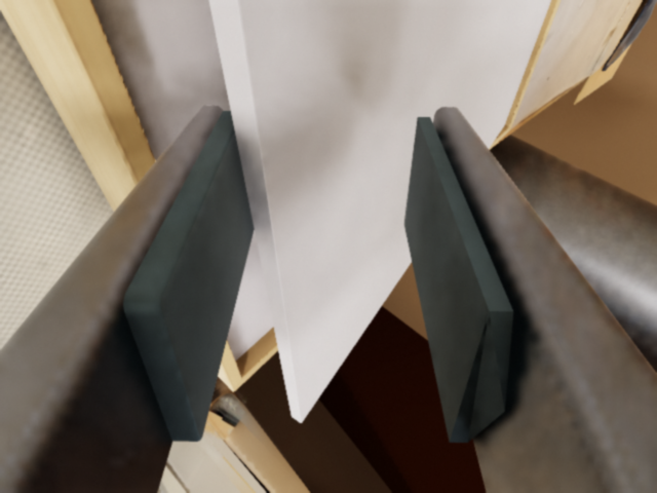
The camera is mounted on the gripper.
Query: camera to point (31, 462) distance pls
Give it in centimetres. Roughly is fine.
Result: 3 cm
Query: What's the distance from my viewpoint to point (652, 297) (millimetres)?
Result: 430 mm
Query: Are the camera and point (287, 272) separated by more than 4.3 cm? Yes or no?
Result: Yes
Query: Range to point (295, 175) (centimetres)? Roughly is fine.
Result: 8 cm
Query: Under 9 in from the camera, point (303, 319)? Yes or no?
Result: Yes
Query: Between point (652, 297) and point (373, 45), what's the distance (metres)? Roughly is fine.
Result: 0.47 m
